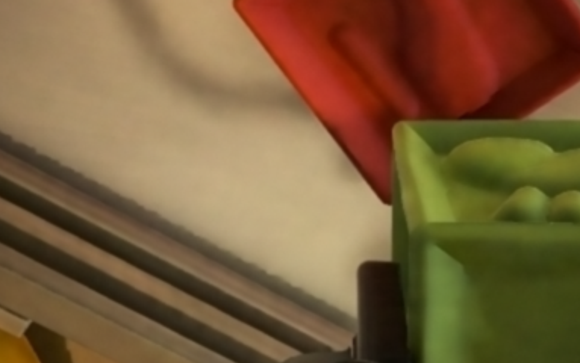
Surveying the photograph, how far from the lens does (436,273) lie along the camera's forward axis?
0.433 ft

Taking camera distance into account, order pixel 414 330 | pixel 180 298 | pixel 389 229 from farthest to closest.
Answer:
pixel 389 229
pixel 180 298
pixel 414 330

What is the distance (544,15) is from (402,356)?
9.4cm

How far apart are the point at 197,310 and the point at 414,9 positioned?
0.307 feet

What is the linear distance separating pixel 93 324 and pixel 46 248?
0.026 m

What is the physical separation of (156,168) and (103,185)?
1.5cm

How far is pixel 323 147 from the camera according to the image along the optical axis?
26.8 centimetres

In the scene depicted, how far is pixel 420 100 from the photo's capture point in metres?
0.210

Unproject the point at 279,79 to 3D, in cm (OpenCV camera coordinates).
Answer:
(-0.3, -2.6, 26.3)

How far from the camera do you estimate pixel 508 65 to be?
0.676 feet

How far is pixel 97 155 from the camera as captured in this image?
0.273 metres

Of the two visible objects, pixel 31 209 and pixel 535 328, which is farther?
pixel 31 209

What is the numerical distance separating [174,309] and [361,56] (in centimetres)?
8.0

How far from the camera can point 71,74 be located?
26.7 cm

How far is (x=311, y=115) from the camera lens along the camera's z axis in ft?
0.870

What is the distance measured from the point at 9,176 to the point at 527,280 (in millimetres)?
164

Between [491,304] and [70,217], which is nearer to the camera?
[491,304]

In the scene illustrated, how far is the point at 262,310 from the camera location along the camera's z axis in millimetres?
268

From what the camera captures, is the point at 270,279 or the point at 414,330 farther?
the point at 270,279

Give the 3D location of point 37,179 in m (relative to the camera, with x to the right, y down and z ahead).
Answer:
(-0.065, -0.001, 0.269)

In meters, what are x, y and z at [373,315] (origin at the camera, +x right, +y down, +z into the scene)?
(0.012, 0.019, 0.145)

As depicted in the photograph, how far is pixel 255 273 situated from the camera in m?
0.280

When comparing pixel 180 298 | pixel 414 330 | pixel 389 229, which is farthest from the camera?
pixel 389 229
